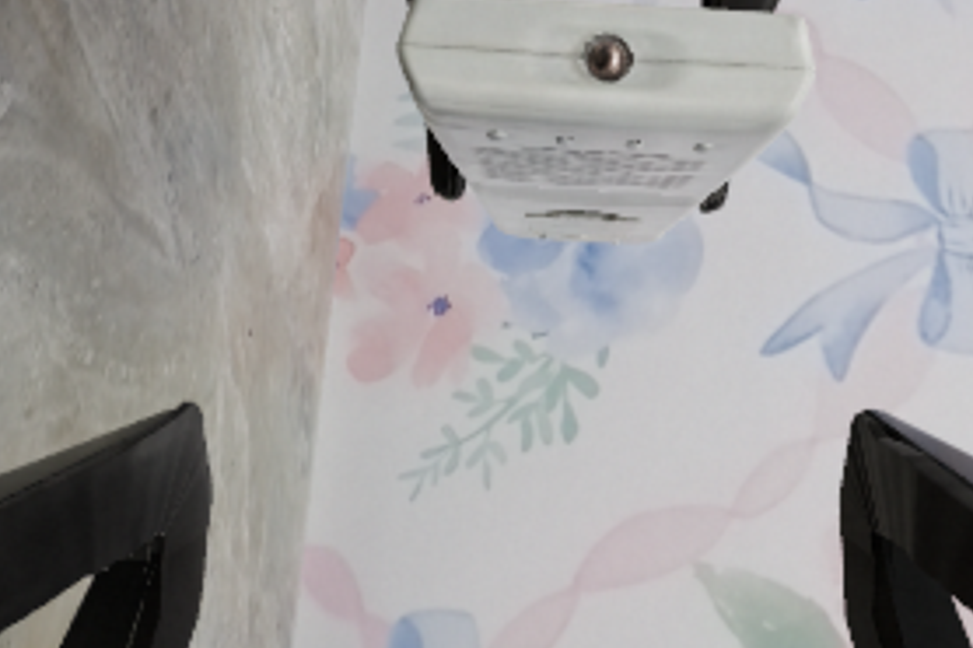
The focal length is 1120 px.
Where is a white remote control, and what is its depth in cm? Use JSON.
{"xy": [502, 78], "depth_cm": 12.8}
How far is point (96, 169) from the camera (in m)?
0.351
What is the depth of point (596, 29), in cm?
13.0
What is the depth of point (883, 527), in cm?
11.5
